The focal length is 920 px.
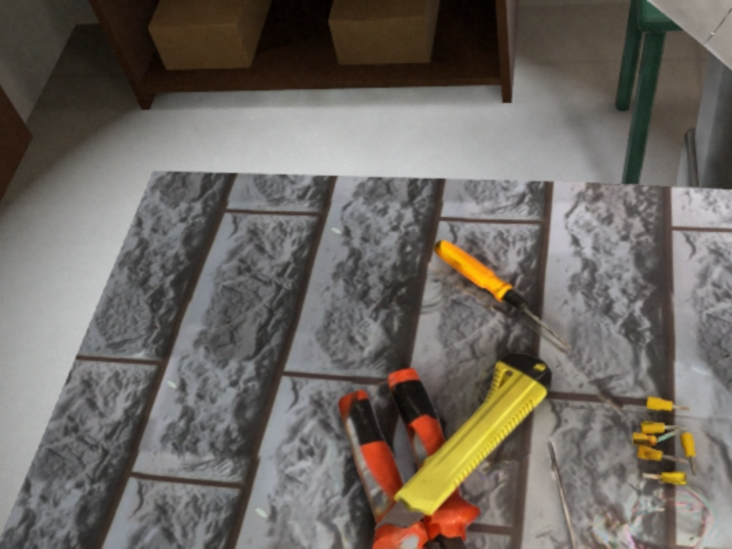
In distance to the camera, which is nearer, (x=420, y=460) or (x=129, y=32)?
(x=420, y=460)

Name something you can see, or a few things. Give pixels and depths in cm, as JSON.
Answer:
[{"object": "stool", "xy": [644, 18], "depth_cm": 134.4}, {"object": "yellow utility knife", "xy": [508, 393], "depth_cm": 61.3}, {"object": "orange handled pliers", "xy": [385, 489], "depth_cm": 58.1}, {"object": "yellow handled screwdriver", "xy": [466, 265], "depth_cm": 68.7}]

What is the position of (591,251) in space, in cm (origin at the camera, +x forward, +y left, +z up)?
(69.3, -17.1, 1.7)

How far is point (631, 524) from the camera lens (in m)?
0.564

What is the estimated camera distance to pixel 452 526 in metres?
0.558

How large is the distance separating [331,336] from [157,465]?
154 millimetres

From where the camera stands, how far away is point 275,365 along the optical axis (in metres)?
0.679

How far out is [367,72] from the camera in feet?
6.398

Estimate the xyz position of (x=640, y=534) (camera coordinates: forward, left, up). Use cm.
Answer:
(55.9, -16.9, -16.0)

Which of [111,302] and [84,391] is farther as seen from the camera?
[111,302]

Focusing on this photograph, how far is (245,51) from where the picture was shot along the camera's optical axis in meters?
1.986

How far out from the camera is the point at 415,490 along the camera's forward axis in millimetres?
562

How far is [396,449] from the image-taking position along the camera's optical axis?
62.2 centimetres

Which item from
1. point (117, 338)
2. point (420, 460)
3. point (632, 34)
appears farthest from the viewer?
point (632, 34)

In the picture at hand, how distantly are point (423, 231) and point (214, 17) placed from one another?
1374 millimetres

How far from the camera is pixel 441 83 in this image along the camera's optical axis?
75.03 inches

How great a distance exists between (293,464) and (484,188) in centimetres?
27.6

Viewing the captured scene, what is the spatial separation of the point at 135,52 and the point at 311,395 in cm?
155.8
